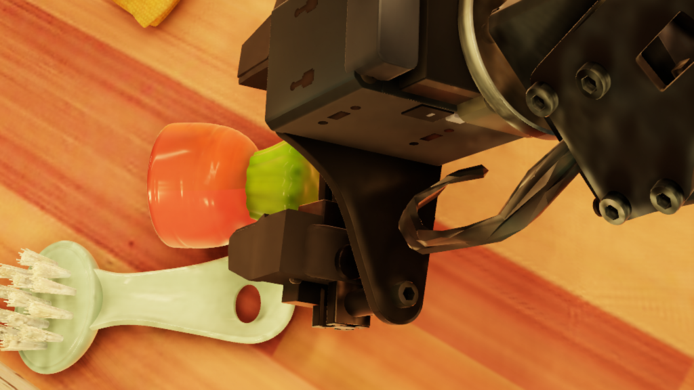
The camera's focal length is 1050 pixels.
measured depth of the spot at (x=253, y=291) (cm): 31
the spot at (x=208, y=41) depth estimate (cm): 34
the brush seen at (x=54, y=299) ↔ the spot at (x=411, y=133) distance (cm): 15
larger camera distance the brush seen at (x=54, y=299) or the spot at (x=596, y=59): brush seen at (x=54, y=299)
closest between the spot at (x=411, y=133) and the spot at (x=77, y=113): spot at (x=411, y=133)
the spot at (x=348, y=15) range from camera (cm): 19
d(the spot at (x=596, y=59), the spot at (x=77, y=113)) (cm): 22
range to the spot at (x=320, y=39) (cm): 20
